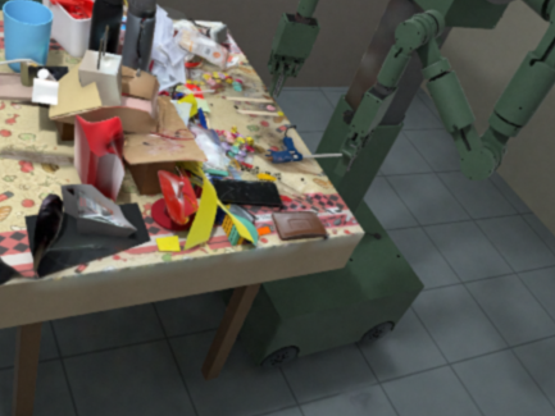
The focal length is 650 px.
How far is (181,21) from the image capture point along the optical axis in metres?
1.92

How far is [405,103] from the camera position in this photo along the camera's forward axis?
172.9 centimetres

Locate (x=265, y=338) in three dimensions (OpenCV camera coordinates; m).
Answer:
(-0.035, 0.400, 1.964)

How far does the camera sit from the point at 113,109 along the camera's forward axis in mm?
1324

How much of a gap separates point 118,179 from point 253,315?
0.86 metres

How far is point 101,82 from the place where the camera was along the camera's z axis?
136.8 centimetres

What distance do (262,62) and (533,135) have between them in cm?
140.4

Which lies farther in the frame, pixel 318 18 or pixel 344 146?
pixel 318 18

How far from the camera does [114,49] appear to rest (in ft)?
5.03

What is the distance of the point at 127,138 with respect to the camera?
4.494 ft

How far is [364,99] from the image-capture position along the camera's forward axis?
132.8 cm

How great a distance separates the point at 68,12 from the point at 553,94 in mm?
2395

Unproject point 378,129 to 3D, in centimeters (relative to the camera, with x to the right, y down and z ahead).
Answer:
(27.2, -20.9, 174.8)

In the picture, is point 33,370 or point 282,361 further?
point 282,361

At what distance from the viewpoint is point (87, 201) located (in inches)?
49.07

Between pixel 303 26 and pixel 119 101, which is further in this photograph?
pixel 303 26

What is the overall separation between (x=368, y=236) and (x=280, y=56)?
0.83 metres
